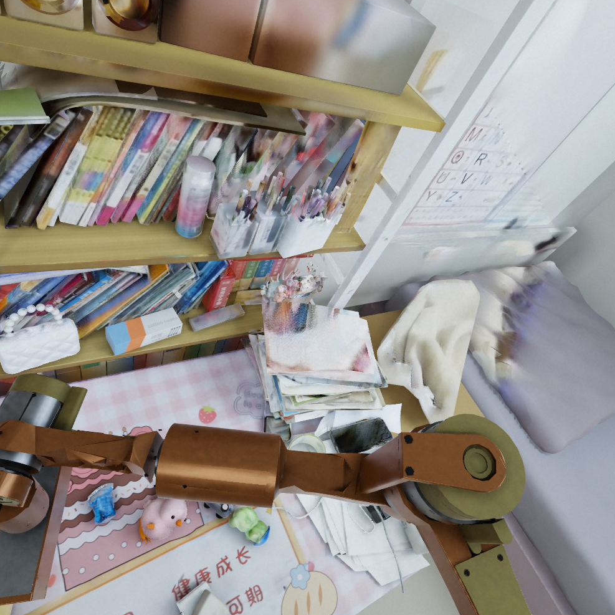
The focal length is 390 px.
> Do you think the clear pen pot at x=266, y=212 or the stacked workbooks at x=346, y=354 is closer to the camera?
Closer: the clear pen pot
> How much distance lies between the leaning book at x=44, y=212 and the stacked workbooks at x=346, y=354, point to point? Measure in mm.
About 630 millimetres apart.
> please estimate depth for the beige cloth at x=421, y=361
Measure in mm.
1172 millimetres, roughly.
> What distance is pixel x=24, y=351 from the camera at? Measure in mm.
677 millimetres.
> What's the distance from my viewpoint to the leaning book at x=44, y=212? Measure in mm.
Close to 563 millimetres.
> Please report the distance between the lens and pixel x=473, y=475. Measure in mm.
227 millimetres, roughly.
